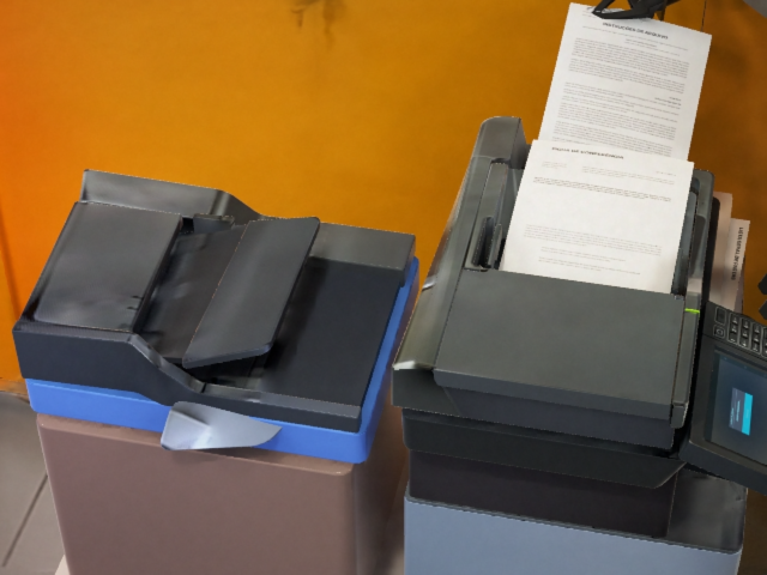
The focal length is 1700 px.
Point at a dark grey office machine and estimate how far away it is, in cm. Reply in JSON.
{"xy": [532, 334], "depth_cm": 195.8}
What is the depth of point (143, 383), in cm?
211.8
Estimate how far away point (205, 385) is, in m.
2.109
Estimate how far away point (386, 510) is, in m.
2.439
